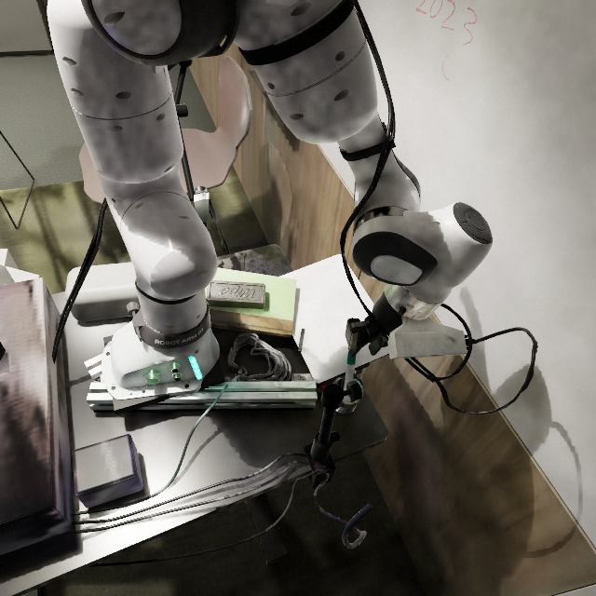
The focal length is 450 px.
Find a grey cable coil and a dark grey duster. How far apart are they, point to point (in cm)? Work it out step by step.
Grey cable coil: pixel (238, 343), depth ≈ 97.2 cm
Dark grey duster: pixel (224, 289), depth ≈ 96.4 cm
Difference across the image ≈ 12.0 cm
Depth difference = 97.2 - 96.4 = 0.8 cm
Straight-line distance = √(difference across the image² + depth difference²) = √(12.0² + 0.8²) = 12.0 cm
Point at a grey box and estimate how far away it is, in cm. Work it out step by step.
Pixel: (112, 469)
Edge pixels: (97, 443), (114, 499)
Span in pixels = √((114 - 97)² + (499 - 443)²) = 59 px
Physical span ≈ 9.8 cm
Distance = focal length × physical span / span in pixels = 450 × 9.8 / 59 = 74.7 cm
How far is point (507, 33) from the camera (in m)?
0.73
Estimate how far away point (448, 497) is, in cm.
121.2
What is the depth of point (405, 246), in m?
0.57
